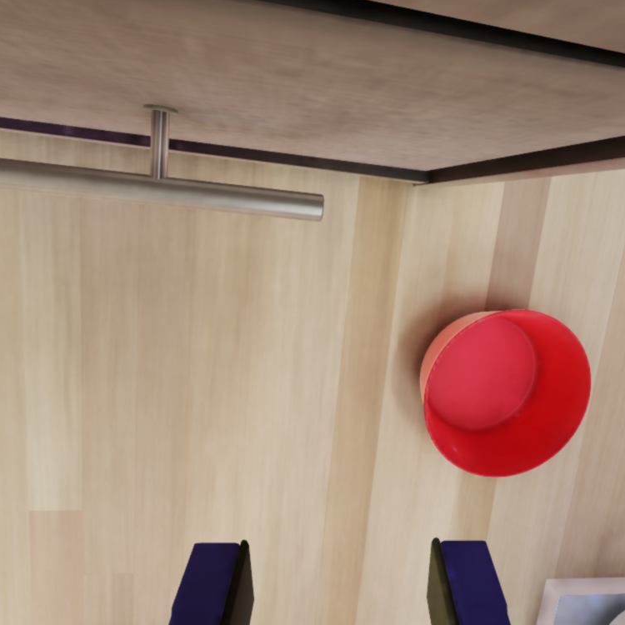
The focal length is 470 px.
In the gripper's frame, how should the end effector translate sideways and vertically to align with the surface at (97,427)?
To line the gripper up with the surface at (97,427) in its own frame, it should move 168 mm to the left and 96 mm down.
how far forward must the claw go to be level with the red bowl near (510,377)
235 mm ahead.
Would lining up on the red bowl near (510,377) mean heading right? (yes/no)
Yes
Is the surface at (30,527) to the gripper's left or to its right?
Left, as far as I can tell.
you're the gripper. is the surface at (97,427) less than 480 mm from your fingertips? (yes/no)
Yes
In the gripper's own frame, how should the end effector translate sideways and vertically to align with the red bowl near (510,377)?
Shift 127 mm to the right and 84 mm down.
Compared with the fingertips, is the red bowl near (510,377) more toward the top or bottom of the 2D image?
The red bowl near (510,377) is nearer the top of the 2D image than the fingertips.
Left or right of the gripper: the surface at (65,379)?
Left, I think.
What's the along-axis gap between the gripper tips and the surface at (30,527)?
The surface at (30,527) is 171 mm ahead.
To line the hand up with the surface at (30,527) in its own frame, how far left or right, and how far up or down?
To line the gripper up with the surface at (30,527) in its own frame, it should move 218 mm to the left and 165 mm down.
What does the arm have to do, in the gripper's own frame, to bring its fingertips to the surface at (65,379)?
The fingertips will meet the surface at (65,379) after a gripper-frame move of 183 mm to the left, 61 mm down and 193 mm forward.
